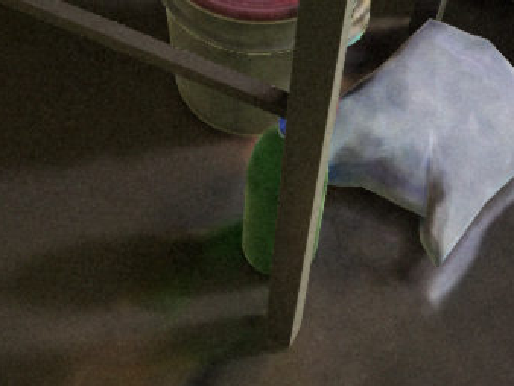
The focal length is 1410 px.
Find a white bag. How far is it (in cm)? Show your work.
Location: (390, 131)
Edge pixels: (366, 77), (498, 191)
Size in pixels = sqrt((498 - 366)**2 + (191 - 77)**2) = 174 px
Actual size ~ 24.0 cm
Distance from the camera = focal length * actual size / size in pixels = 1410 * 24.0 / 174 = 194.5 cm
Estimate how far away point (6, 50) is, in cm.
211.7
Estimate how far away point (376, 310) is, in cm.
189.9
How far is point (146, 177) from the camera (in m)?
2.010
